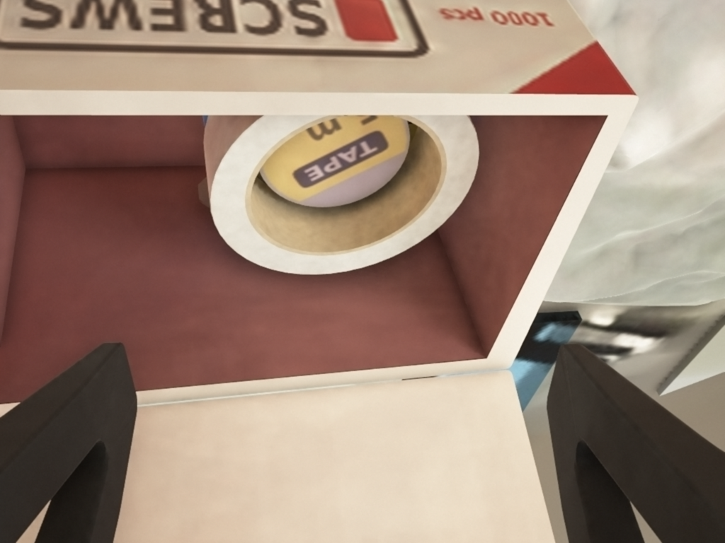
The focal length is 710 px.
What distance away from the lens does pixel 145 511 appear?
154 millimetres

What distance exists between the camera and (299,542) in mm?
157

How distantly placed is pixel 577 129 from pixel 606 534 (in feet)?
0.249

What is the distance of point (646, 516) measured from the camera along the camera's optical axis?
79 millimetres

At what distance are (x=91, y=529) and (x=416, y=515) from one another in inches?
3.44

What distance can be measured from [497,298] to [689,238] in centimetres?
12.4

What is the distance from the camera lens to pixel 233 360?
171 mm

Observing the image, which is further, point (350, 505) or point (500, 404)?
point (500, 404)

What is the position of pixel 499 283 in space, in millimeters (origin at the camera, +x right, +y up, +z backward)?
(34, -3, -174)

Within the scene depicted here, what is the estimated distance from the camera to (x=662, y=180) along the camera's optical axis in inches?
8.64

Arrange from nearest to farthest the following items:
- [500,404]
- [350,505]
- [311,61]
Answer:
[311,61] < [350,505] < [500,404]

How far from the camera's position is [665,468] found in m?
0.075

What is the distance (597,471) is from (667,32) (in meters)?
0.130

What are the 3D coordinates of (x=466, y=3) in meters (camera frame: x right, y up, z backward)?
(0.020, 0.052, -0.136)

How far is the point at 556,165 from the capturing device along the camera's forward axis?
0.475 ft

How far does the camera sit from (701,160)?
0.694 feet
